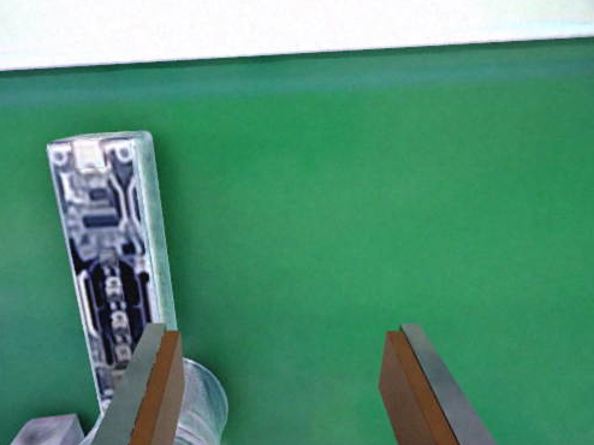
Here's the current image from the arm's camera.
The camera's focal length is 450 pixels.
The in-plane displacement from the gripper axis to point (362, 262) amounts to 36 mm to the right and 20 mm down.
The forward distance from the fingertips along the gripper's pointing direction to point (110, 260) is 46 mm.
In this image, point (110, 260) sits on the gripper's left.
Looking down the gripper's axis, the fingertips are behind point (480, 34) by 70 mm.
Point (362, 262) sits 174 mm from the camera.
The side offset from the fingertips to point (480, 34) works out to 60 mm to the right.
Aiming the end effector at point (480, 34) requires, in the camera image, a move up.
